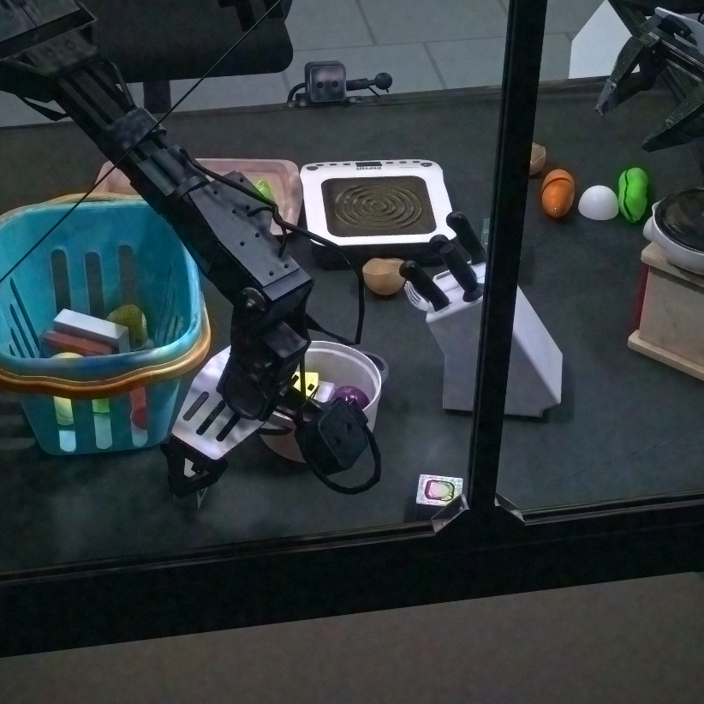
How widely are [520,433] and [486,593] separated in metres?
0.15

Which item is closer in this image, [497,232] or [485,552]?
[497,232]

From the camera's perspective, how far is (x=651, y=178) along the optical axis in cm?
177.6

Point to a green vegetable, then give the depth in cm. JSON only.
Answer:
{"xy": [632, 198], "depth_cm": 169.0}

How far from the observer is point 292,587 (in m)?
1.29

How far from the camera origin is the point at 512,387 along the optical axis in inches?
55.77

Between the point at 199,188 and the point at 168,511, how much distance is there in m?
0.30

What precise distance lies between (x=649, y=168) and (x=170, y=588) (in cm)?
81.8

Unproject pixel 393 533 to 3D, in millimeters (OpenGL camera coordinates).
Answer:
(34, -150, -1301)

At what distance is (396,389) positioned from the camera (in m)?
1.47

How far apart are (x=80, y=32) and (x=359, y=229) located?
453 millimetres

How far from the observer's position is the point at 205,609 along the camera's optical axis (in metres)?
1.33

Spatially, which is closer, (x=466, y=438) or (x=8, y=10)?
(x=8, y=10)

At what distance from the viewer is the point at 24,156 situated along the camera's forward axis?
5.871 feet

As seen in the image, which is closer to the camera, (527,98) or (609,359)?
(527,98)

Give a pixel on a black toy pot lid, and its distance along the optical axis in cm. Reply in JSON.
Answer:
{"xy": [695, 209], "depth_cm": 144.5}

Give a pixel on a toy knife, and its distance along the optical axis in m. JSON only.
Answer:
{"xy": [459, 226], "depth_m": 1.385}

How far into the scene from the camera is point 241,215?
3.888ft

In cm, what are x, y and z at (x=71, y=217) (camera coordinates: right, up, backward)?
(-26.2, 12.5, -147.4)

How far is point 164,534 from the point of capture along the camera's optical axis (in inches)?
51.76
